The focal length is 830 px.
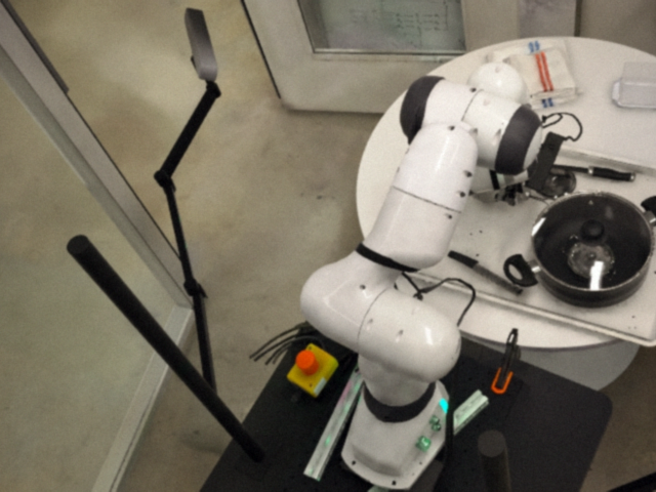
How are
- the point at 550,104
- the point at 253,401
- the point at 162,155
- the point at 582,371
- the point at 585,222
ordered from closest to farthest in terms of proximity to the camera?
the point at 585,222 → the point at 550,104 → the point at 582,371 → the point at 253,401 → the point at 162,155

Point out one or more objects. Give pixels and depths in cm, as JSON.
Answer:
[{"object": "black utensil", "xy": [623, 176], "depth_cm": 187.3}, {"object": "yellow emergency stop box", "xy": [317, 391], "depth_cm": 155.7}, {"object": "black pot", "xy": [591, 301], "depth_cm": 168.6}, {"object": "glass lid", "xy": [597, 239], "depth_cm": 167.6}]

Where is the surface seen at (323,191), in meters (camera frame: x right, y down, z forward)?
(-0.016, -0.197, 2.986)

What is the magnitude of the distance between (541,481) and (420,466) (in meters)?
0.210

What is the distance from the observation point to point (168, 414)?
103.63 inches

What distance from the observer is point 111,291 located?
1.024 meters

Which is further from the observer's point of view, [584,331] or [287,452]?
[584,331]

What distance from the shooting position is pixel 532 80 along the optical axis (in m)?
2.061

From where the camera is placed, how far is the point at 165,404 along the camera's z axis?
2.655m

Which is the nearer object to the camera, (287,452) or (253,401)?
(287,452)

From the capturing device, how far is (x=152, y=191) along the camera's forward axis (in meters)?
3.166

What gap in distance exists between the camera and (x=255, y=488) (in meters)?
1.527

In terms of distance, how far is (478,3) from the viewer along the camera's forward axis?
8.384 feet

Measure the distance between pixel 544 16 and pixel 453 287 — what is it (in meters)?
1.269

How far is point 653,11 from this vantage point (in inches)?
100.33

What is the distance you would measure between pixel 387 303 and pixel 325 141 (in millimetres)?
1998

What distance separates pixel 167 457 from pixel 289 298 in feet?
2.070

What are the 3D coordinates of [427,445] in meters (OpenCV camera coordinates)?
(0.170, 0.338, 1.407)
